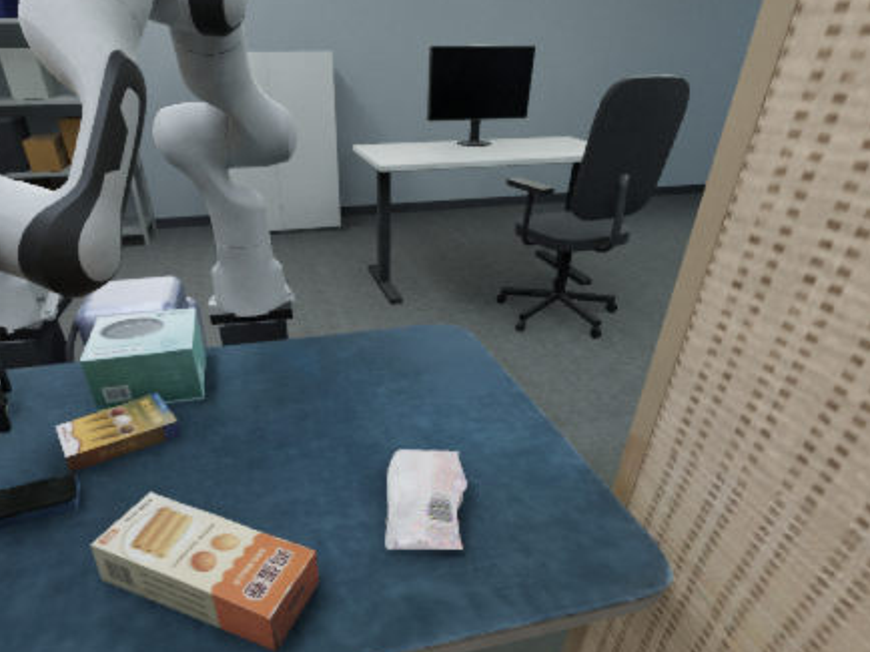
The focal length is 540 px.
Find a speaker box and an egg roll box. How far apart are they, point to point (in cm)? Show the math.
Speaker box: pixel (163, 342), depth ~ 85.0 cm
Egg roll box: pixel (255, 578), depth ~ 51.8 cm
Difference across the image ~ 35.1 cm
Depth difference = 85.0 - 51.8 = 33.2 cm
Straight-line distance = sqrt(difference across the image**2 + depth difference**2) = sqrt(35.1**2 + 33.2**2) = 48.3 cm
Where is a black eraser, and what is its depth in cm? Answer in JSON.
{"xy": [27, 506], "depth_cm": 64.7}
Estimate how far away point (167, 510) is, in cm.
59.5
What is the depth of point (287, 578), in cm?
51.9
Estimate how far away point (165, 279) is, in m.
1.26
